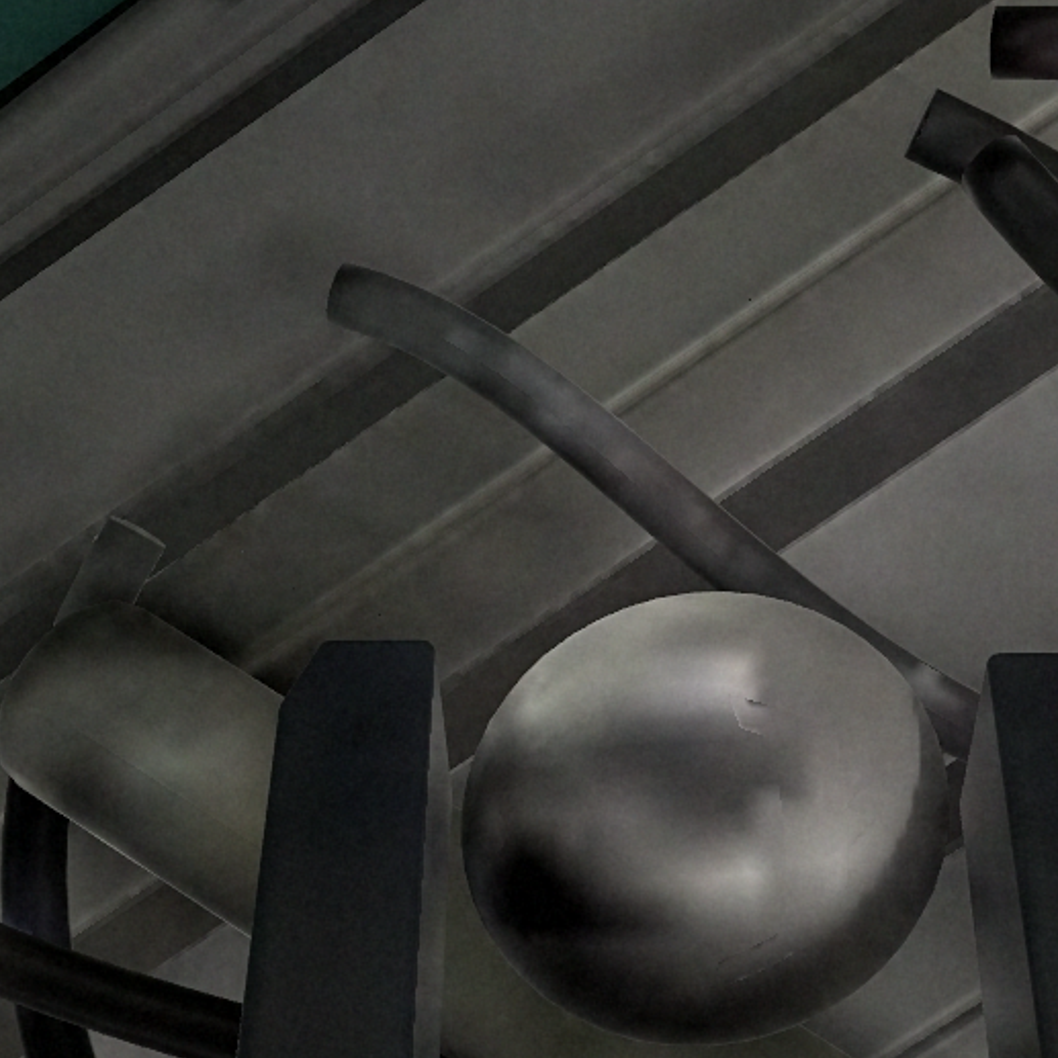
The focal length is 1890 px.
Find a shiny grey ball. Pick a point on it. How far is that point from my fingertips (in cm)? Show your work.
Where the fingertips would meet: pixel (706, 727), depth ≈ 12.5 cm
Shiny grey ball: pixel (772, 876), depth ≈ 11.0 cm
Ahead = object depth - fingertip depth = 11.0 - 12.5 = -1.5 cm
Right of the fingertips ≈ 0.4 cm
Down from the fingertips ≈ 0.7 cm
Straight-line distance = √(ahead² + right² + down²) = √((-1.5)² + 0.4² + 0.7²) = 1.7 cm
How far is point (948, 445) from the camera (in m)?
0.163
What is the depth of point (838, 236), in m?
0.165
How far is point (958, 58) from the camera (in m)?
0.165
